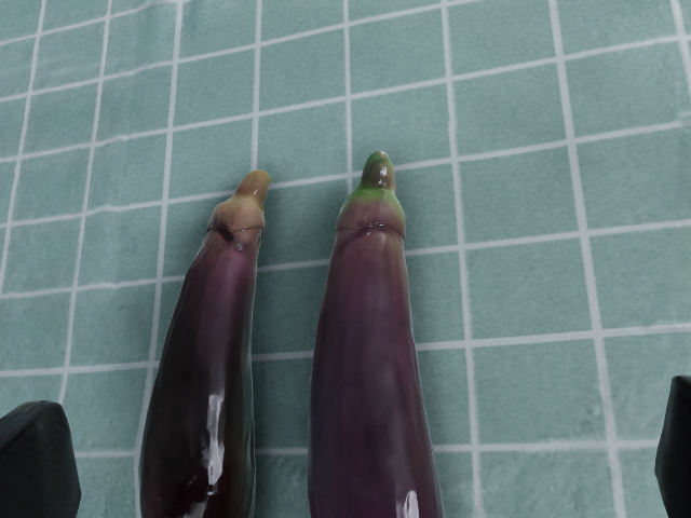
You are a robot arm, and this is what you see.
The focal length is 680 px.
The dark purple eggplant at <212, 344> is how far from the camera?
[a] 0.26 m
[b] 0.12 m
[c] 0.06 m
a
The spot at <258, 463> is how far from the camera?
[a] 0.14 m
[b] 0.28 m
b
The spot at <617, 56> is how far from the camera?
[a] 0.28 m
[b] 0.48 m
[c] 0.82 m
a
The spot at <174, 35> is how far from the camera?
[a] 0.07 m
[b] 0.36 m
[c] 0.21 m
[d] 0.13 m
b
